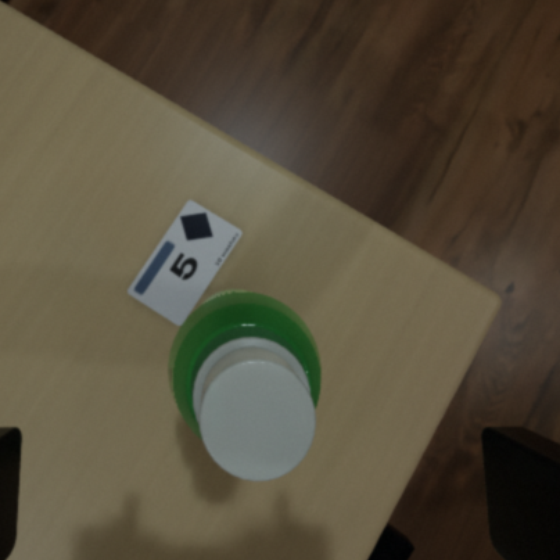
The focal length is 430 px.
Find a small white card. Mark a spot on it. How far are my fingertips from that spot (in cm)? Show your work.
Where the fingertips would meet: pixel (248, 458), depth ≈ 9.3 cm
Small white card: pixel (210, 239), depth ≈ 32.7 cm
Ahead = object depth - fingertip depth = 32.7 - 9.3 = 23.4 cm
Right of the fingertips ≈ -1.6 cm
Down from the fingertips ≈ -4.3 cm
Total distance = √(ahead² + right² + down²) = √(23.4² + (-1.6)² + (-4.3)²) = 23.8 cm
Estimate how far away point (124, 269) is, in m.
0.327
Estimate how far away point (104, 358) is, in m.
0.319
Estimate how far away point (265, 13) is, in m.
0.828
